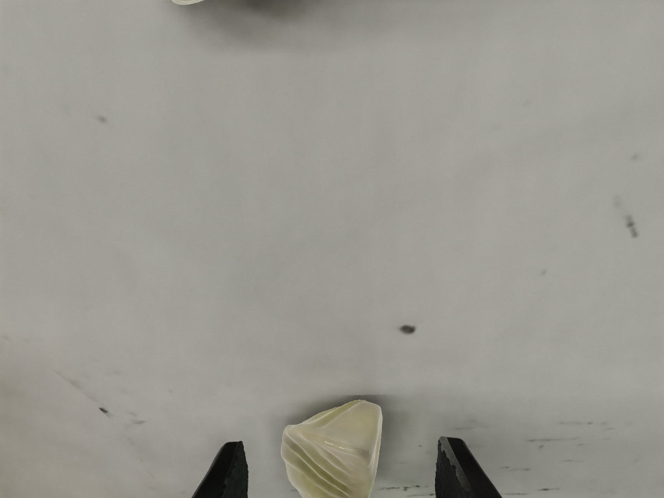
**Question:** quick check: point (x=177, y=460) or point (x=534, y=318) closer to cam?
**Answer:** point (x=534, y=318)

**Question:** The yellow green dumpling at (x=346, y=441) — depth in mm? Just the number.
**Answer:** 115

**Question:** Estimate how far the yellow green dumpling at (x=346, y=441) lies from point (x=543, y=396) in the physical scene. Report lengths in mm. Just the number.
**Answer:** 71

**Question:** How much farther from the viewer is point (x=543, y=396) than point (x=434, y=231) in mm? Just the number.
**Answer:** 36

**Question:** Find the distance between point (x=434, y=231) and point (x=224, y=342). Report lengths in mm. Just the number.
**Answer:** 67

**Question:** How far away does point (x=224, y=342) sit from the point where this was shot in mm? Just the number.
**Answer:** 131

